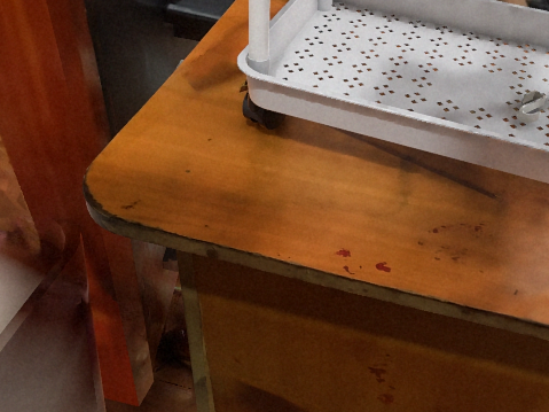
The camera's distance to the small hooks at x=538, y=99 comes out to 481 mm.
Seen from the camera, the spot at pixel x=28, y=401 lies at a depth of 646 mm.
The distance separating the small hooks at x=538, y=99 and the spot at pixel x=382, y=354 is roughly 258 mm.
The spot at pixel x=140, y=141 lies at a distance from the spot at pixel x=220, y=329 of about 196 mm.
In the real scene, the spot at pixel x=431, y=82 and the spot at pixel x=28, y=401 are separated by 536 mm, point to point.
